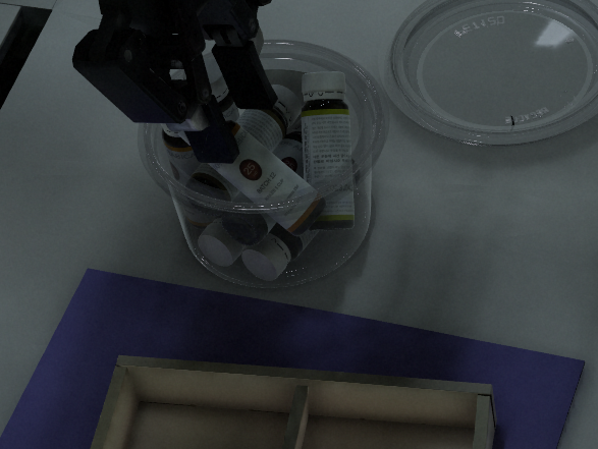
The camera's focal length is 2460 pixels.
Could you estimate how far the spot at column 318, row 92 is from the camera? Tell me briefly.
Looks like 4 feet.
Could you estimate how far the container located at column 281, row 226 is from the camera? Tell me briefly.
Looks like 4 feet.
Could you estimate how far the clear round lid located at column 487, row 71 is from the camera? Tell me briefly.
Looks like 4 feet.
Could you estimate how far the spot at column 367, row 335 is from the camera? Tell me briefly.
Looks like 4 feet.
